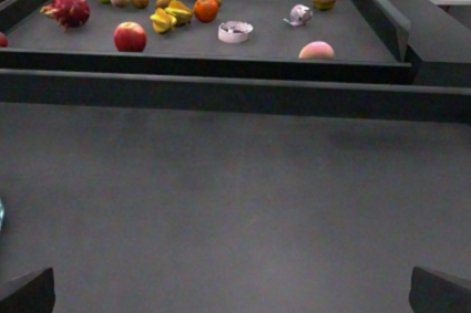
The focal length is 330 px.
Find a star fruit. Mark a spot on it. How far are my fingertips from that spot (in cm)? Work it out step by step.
Where the fingertips would meet: at (232, 291), depth ~ 7.9 cm
Star fruit: at (185, 18), depth ~ 96.9 cm
Forward = object depth - fingertip depth = 96.9 - 7.9 = 89.0 cm
Right of the fingertips ~ -2.4 cm
Down from the fingertips ~ -45.6 cm
Straight-line distance = sqrt(forward**2 + right**2 + down**2) = sqrt(89.0**2 + (-2.4)**2 + (-45.6)**2) = 100.0 cm
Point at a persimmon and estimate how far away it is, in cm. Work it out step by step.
Location: (208, 7)
Edges: (194, 10), (218, 10)
Apparent span = 218 - 194 = 24 px
Real span ~ 7.2 cm
Distance from the camera = focal length * real span / apparent span = 330 * 7.2 / 24 = 99.0 cm
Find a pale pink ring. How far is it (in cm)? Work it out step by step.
Location: (235, 33)
Edges: (218, 32), (251, 32)
Apparent span = 251 - 218 = 33 px
Real span ~ 9.0 cm
Distance from the camera = focal length * real span / apparent span = 330 * 9.0 / 33 = 90.0 cm
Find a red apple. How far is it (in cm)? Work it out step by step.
Location: (128, 32)
Edges: (114, 37), (146, 37)
Apparent span = 146 - 114 = 32 px
Real span ~ 7.6 cm
Distance from the camera = focal length * real span / apparent span = 330 * 7.6 / 32 = 78.4 cm
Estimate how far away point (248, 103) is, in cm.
74.4
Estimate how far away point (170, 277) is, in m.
0.461
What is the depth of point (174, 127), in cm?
72.1
